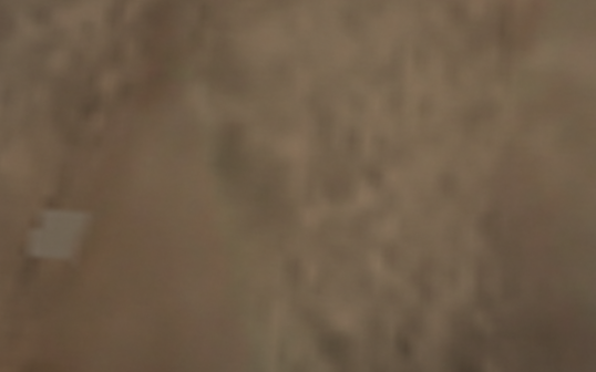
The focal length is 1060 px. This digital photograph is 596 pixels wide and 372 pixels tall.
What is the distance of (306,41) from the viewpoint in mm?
128

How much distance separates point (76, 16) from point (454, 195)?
51mm

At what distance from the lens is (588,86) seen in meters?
0.126

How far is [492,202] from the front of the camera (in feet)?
0.409

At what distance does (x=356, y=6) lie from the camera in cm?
12.8

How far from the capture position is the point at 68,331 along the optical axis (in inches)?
4.88

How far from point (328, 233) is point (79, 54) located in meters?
0.037

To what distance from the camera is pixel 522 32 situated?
0.127 metres

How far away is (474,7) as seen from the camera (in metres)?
0.128

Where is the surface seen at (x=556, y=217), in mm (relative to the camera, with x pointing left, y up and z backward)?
(-30, -4, -124)

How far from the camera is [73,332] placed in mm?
124

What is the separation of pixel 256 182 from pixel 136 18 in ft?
0.082

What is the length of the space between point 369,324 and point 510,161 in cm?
2.5

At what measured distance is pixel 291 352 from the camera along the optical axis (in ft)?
0.403

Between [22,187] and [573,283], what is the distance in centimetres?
6.6

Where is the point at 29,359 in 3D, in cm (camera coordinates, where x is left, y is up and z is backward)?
(3.1, -2.0, -12.4)

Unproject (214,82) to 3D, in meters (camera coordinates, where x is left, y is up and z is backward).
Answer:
(0.010, 0.012, -0.127)

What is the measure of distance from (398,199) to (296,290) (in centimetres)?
1.6
